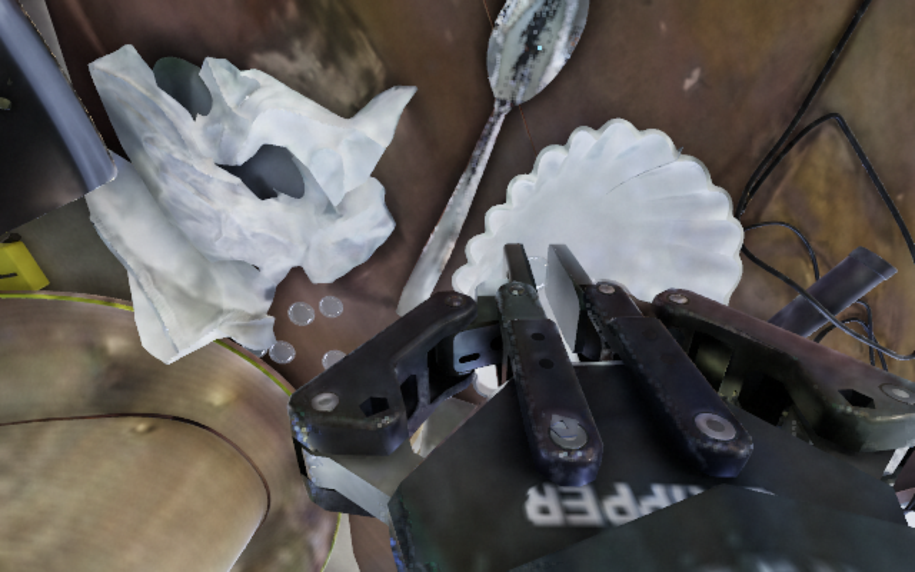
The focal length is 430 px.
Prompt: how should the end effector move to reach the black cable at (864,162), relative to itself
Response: Right 0.199 metres, up 0.022 metres, forward 0.091 metres

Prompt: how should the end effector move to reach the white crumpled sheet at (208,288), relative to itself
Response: Left 0.183 metres, down 0.052 metres, forward 0.082 metres

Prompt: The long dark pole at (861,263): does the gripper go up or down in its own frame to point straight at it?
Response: Down

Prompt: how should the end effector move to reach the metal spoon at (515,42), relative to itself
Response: Left 0.001 metres, up 0.081 metres, forward 0.093 metres

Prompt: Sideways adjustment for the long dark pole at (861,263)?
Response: Right 0.180 metres

